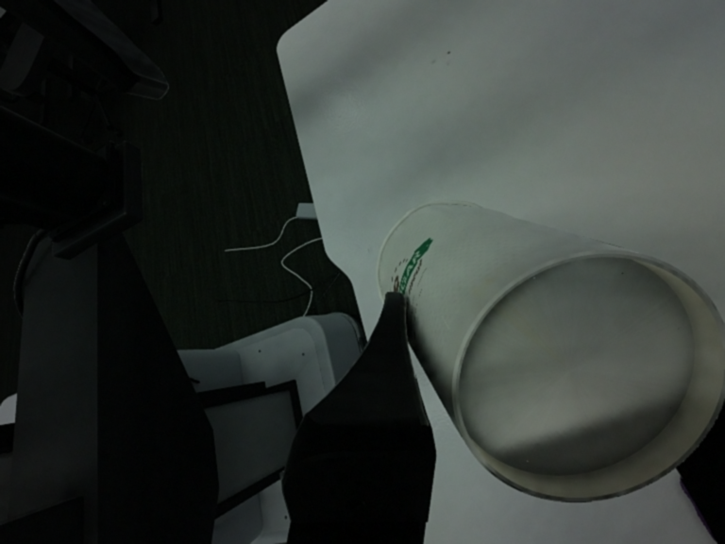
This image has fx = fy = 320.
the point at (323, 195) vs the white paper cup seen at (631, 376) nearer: white paper cup seen at (631, 376)
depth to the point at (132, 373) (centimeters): 34.2
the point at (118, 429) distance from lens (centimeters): 30.5
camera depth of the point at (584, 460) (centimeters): 7.7
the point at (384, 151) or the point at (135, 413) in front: point at (135, 413)
